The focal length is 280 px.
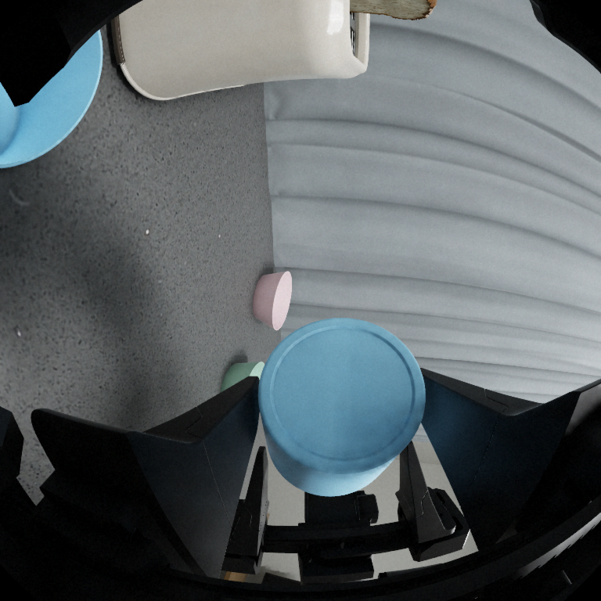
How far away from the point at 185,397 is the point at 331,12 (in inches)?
15.60

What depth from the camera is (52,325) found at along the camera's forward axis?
13.2 cm

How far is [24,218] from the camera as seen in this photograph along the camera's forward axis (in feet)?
0.320

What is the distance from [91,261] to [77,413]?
0.120 m

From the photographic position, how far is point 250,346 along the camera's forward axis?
1.723 ft

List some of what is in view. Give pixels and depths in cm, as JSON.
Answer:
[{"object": "pink bowl", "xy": [276, 302], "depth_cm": 57.8}, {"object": "blue cup", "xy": [332, 432], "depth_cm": 7.6}]

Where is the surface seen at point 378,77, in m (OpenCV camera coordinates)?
(0.116, -0.334, 0.305)

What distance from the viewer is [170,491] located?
3.8 cm

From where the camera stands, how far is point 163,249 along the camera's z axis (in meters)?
0.238

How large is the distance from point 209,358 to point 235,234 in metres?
0.180

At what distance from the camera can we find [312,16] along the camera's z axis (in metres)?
0.088

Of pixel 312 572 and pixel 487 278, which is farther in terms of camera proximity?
pixel 487 278

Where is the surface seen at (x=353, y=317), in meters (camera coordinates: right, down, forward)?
(0.131, 0.042, 0.674)

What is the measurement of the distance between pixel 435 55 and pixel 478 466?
0.482 m

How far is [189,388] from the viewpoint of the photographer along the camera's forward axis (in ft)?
1.075

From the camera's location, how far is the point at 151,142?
183 mm

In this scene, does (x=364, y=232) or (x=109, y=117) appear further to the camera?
(x=364, y=232)
